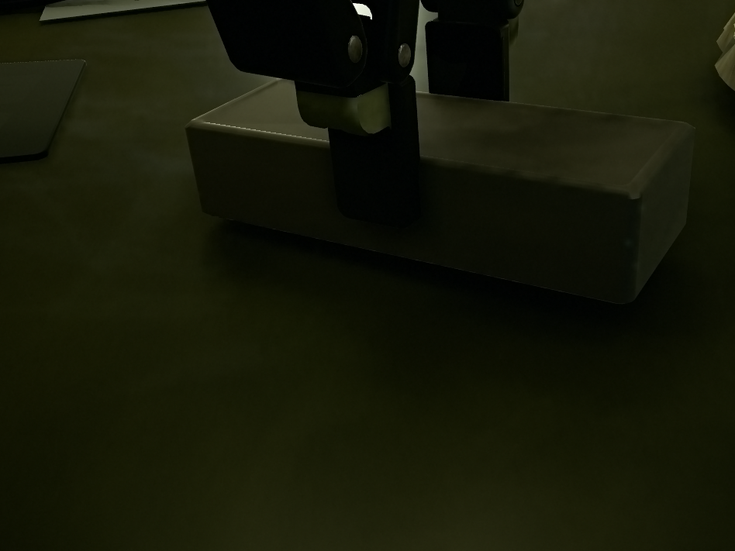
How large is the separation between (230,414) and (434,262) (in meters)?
0.064

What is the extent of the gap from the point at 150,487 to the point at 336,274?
8.2cm

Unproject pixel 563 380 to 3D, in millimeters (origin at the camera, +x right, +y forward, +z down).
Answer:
(42, 191, 23)

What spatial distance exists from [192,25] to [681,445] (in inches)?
13.71

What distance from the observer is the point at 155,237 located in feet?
0.858

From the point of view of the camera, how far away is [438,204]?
21.2 cm

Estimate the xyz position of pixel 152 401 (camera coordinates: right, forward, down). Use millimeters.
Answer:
(-47, 197, 28)

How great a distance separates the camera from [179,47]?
417 mm

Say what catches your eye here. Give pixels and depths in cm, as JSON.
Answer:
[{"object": "gray block", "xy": [613, 180], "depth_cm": 19.2}]

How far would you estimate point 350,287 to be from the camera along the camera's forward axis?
23.0cm

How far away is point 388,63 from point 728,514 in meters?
0.110

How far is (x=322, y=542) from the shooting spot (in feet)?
0.520

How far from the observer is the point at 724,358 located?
193 millimetres

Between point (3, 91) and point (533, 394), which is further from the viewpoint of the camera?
point (3, 91)

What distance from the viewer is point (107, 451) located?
0.184m

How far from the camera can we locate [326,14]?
6.48 inches

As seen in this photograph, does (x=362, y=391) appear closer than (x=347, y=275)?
Yes

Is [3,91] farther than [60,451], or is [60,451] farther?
[3,91]
